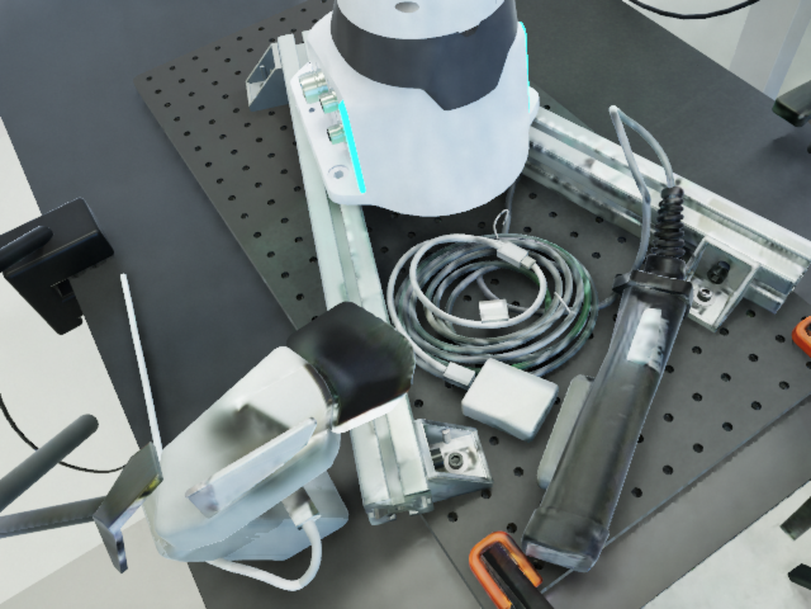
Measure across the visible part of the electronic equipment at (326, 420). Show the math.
Real size ≈ 14.9 cm
Edges: (172, 559), (411, 345)
Size in the image = √((411 - 172)² + (559 - 345)²) = 321 px
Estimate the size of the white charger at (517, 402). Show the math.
Real size ≈ 5.1 cm
Edges: (472, 383), (547, 415)
Size in the image = √((547 - 472)² + (415 - 383)²) = 82 px
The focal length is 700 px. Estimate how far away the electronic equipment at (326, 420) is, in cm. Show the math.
Depth = focal length × real size / size in the image = 700 × 14.9 / 321 = 32.5 cm
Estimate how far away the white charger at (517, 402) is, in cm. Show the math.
Depth = focal length × real size / size in the image = 700 × 5.1 / 82 = 43.5 cm
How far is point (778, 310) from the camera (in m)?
0.487
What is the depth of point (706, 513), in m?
0.426
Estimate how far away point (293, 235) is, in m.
0.566
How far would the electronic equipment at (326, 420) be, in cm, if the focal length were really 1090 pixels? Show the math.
Depth = focal length × real size / size in the image = 1090 × 14.9 / 321 = 50.6 cm
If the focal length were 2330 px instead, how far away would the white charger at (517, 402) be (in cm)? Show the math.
Depth = focal length × real size / size in the image = 2330 × 5.1 / 82 = 144.9 cm
